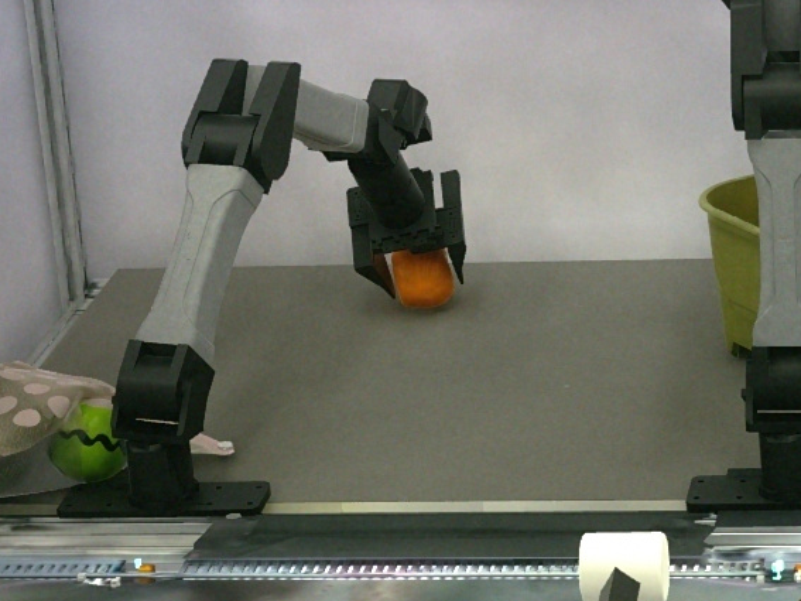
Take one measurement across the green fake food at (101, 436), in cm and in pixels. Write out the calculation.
Actual span ≈ 7.3 cm
Edges: (101, 407), (101, 480)
Span in the image = 480 − 407 = 73 px
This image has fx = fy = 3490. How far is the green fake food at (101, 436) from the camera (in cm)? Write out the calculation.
Depth = focal length × actual span ÷ span in the image = 3490 × 7.3 ÷ 73 = 349.0 cm
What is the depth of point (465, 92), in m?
3.941
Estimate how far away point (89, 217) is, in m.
4.065
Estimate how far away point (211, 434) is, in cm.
354.8
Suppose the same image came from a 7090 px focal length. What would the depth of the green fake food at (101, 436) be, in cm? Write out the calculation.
Depth = focal length × actual span ÷ span in the image = 7090 × 7.3 ÷ 73 = 709.0 cm
